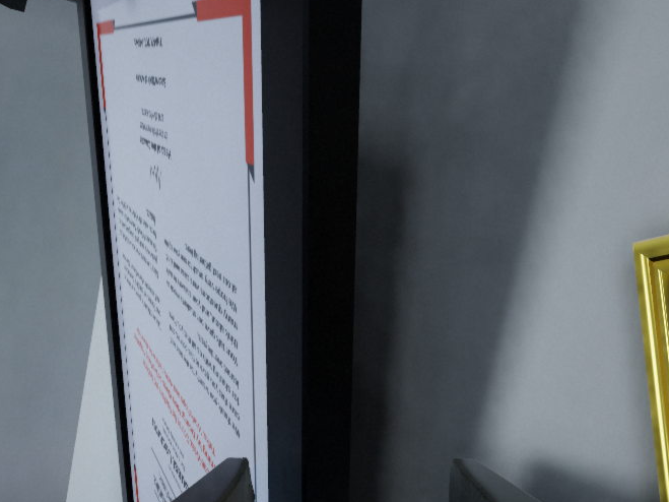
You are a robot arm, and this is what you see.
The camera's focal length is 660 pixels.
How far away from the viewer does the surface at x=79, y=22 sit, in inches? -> 12.5 inches.
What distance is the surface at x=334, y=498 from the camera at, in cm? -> 14.0 centimetres.
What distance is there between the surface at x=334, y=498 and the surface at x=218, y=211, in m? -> 0.078 metres.
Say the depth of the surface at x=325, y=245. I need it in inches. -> 4.8 inches.
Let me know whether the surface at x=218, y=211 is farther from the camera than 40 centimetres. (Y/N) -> N.
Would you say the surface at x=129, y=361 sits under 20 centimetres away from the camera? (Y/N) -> N.
